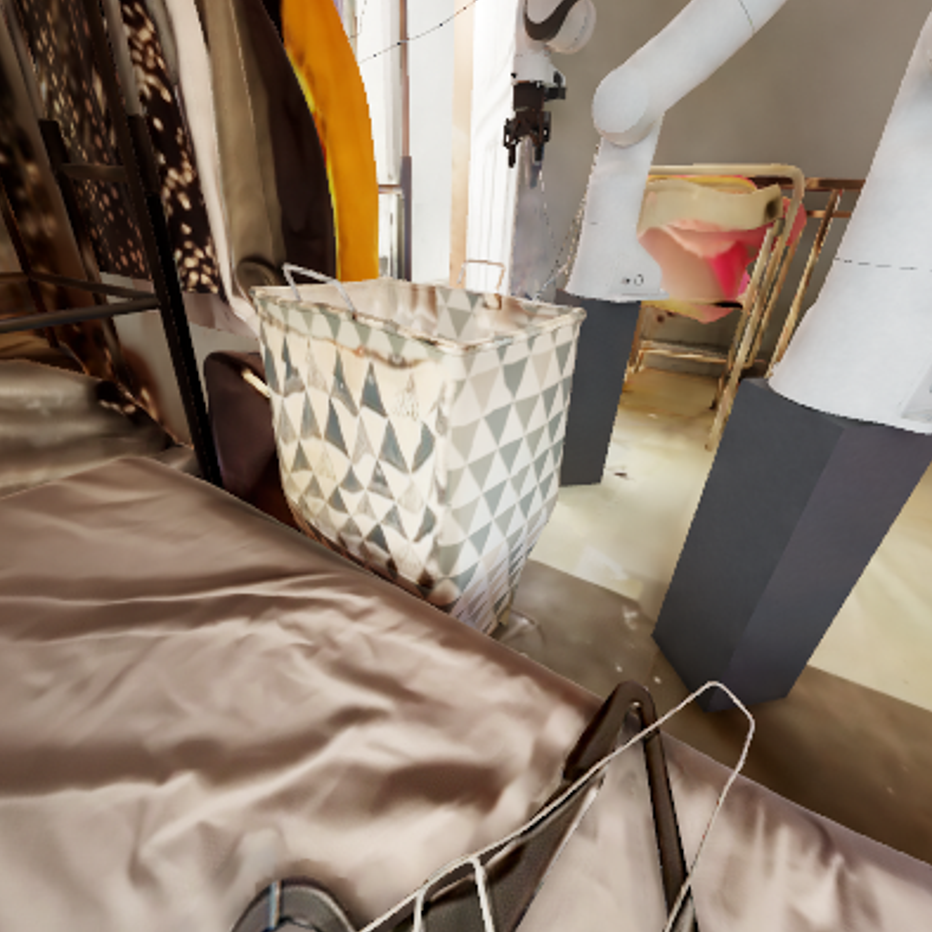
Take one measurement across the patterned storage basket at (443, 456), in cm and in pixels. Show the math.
Actual span ≈ 40.3 cm
Edges: (274, 430), (560, 474)
Span in the image = √((560 − 274)² + (474 − 430)²) = 289 px
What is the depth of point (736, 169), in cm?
106.2
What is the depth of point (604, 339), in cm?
103.4
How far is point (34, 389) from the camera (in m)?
0.82
